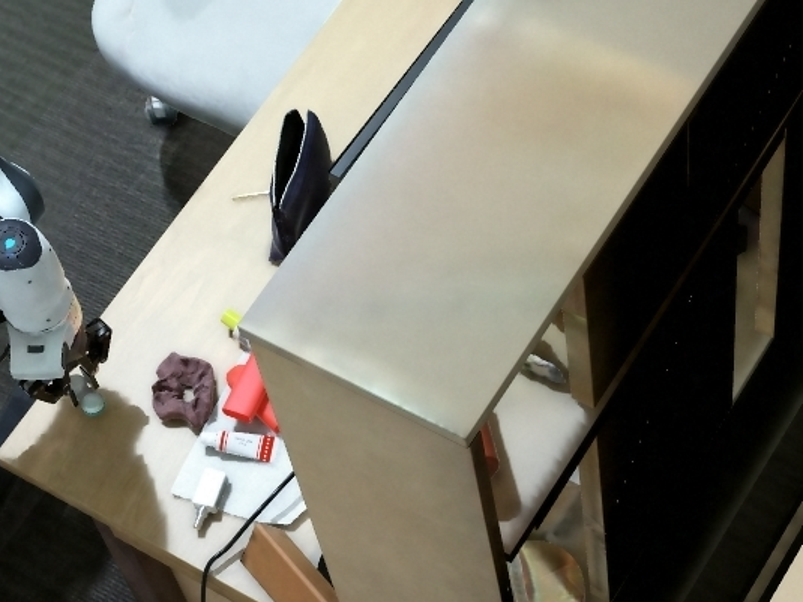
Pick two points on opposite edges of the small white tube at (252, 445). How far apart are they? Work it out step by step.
True span ≈ 8.0 cm
Opposite edges: (216, 438), (277, 450)
Apparent span = sqrt((277 - 216)^2 + (450 - 438)^2) = 62 px
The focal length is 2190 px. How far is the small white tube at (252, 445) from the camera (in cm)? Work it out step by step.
Depth = focal length * true span / apparent span = 2190 * 8.0 / 62 = 282.6 cm
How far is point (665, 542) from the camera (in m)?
2.817
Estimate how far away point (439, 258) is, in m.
2.006
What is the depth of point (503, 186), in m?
2.036
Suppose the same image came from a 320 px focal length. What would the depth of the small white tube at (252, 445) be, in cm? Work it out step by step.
Depth = focal length * true span / apparent span = 320 * 8.0 / 62 = 41.3 cm
